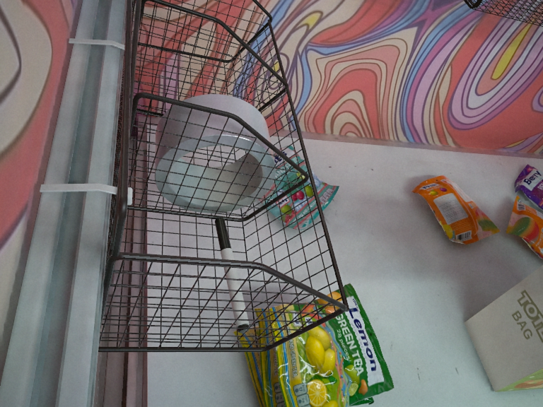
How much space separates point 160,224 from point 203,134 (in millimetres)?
388

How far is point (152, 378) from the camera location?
517mm

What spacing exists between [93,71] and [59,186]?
0.110 metres

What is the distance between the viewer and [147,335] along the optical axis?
0.553 metres

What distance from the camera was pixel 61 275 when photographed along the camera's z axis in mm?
189

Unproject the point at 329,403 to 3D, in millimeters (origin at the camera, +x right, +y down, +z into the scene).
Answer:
(62, 213, 452)

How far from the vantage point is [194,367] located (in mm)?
539

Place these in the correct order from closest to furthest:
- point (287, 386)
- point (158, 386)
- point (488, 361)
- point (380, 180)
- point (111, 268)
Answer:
1. point (111, 268)
2. point (287, 386)
3. point (158, 386)
4. point (488, 361)
5. point (380, 180)

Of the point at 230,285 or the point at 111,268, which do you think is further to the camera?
the point at 230,285

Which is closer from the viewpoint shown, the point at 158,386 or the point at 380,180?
the point at 158,386

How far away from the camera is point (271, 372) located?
49.7 centimetres

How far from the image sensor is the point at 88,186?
0.678 feet

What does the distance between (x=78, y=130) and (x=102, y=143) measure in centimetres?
2.3

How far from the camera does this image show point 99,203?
0.206m

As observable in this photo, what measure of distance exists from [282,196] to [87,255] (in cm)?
19.5

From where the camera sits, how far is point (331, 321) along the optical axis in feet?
1.628

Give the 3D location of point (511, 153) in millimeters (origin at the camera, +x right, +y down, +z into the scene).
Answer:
(615, -128, 1087)

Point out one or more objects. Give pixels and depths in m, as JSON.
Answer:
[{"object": "orange snack bag", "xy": [475, 227], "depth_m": 0.800}, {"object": "black wire basket", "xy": [123, 197], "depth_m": 0.163}]
